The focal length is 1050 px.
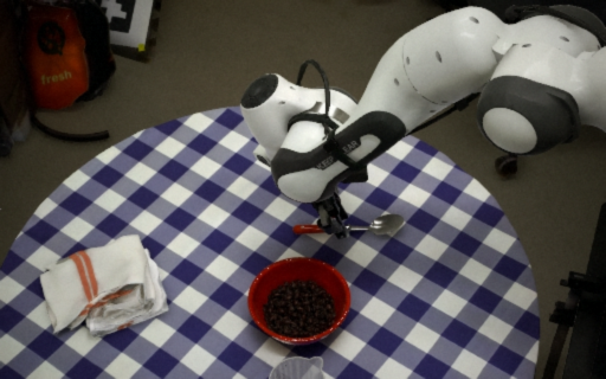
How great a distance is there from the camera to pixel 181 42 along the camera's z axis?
3.275 metres

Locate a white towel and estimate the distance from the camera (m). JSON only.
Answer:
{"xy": [109, 302], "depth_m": 1.693}

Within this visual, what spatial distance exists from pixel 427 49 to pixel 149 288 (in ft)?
2.200

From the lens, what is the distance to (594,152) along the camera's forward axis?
2920mm

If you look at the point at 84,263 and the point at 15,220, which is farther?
the point at 15,220

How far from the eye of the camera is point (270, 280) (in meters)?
1.716

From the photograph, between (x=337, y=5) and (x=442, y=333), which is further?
(x=337, y=5)

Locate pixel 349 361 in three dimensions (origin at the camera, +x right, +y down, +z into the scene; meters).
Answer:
(0.074, 0.272, 1.652)

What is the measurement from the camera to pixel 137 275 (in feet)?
5.544

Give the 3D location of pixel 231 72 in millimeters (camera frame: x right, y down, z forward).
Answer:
(-217, -354, 3176)

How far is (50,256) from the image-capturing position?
5.926 ft

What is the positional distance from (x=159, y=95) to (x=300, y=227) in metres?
1.414

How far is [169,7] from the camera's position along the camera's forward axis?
338.6 cm

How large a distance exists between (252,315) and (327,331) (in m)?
0.121

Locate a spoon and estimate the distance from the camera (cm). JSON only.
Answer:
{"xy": [397, 220], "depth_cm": 181.6}

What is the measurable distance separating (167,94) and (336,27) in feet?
1.916

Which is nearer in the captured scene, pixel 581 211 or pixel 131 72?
pixel 581 211

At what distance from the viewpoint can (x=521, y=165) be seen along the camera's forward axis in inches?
114.04

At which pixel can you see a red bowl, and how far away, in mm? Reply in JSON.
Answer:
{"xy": [258, 286], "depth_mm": 1694}

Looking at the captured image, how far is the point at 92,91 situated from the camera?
3.091 m
